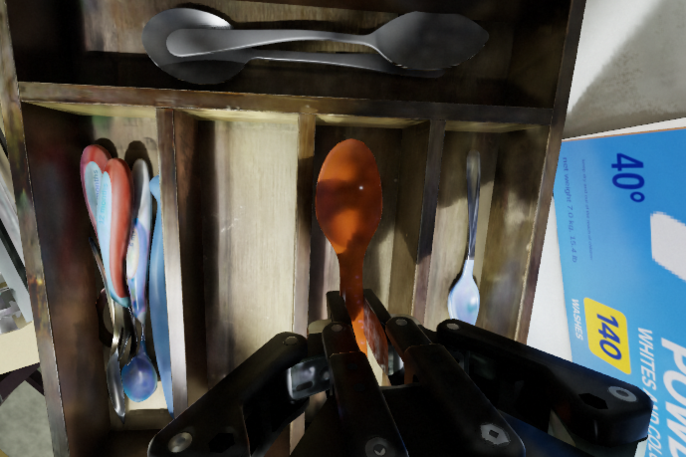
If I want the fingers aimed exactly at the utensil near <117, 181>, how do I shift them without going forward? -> 5.0 in left, then 2.6 in up.
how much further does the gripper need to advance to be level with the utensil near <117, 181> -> 1.2 in.
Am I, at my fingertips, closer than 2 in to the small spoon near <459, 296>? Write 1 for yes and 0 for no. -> 0
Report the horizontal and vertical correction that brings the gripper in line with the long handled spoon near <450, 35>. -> 2.8 in right, then 6.1 in up.
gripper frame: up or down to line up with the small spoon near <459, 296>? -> Down.
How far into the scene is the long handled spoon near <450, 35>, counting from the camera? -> 7.7 in.
